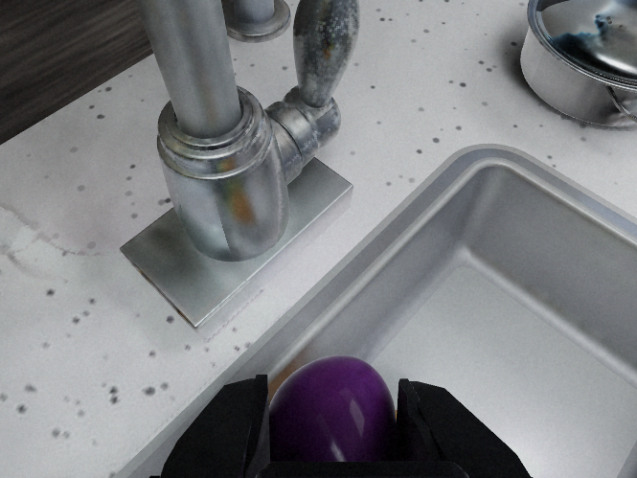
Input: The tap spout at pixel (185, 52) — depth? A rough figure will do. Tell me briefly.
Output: Roughly 4 inches from the viewpoint.
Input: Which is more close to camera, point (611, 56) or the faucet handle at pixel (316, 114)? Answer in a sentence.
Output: The faucet handle at pixel (316, 114) is nearer the lens.
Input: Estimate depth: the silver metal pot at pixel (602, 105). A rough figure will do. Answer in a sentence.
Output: It's about 9 inches away.
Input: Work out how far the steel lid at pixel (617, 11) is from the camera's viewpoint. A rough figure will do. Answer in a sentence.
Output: It's 8 inches away.
